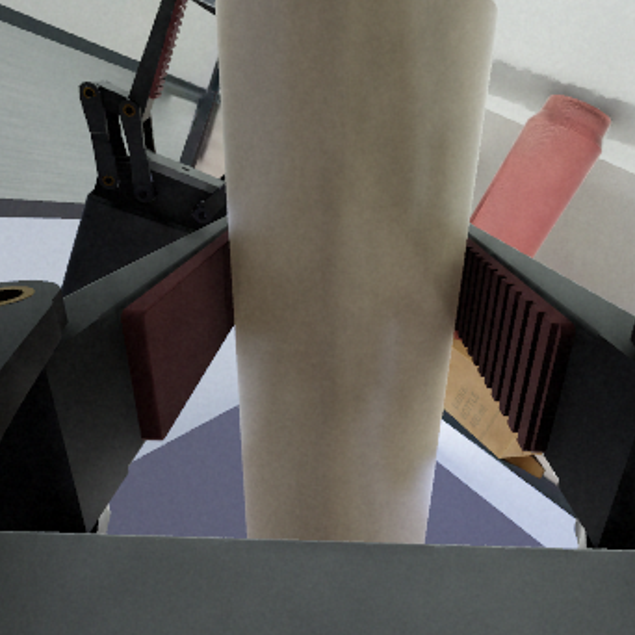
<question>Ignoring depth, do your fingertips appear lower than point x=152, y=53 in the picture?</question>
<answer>Yep.</answer>
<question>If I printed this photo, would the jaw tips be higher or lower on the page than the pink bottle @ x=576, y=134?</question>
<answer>Lower.</answer>
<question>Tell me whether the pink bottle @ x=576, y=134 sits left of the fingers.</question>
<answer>Nope.</answer>
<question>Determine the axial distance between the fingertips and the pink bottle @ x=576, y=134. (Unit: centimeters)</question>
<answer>About 18.0cm.</answer>
